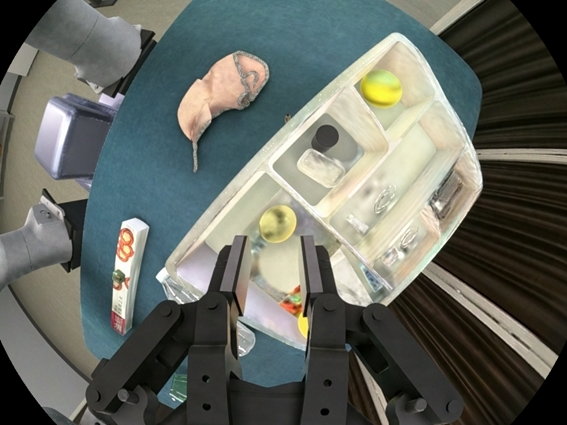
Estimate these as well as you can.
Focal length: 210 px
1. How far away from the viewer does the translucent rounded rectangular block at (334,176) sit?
Approx. 136 mm
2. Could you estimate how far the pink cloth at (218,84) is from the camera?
Approx. 287 mm
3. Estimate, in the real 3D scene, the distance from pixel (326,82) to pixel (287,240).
Approx. 299 mm
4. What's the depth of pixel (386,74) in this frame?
Approx. 117 mm
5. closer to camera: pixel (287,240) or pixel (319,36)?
Pixel (287,240)
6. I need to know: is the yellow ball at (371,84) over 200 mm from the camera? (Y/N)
N
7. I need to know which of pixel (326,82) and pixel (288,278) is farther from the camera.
Pixel (326,82)
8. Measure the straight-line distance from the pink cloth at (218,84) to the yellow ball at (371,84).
Approx. 258 mm
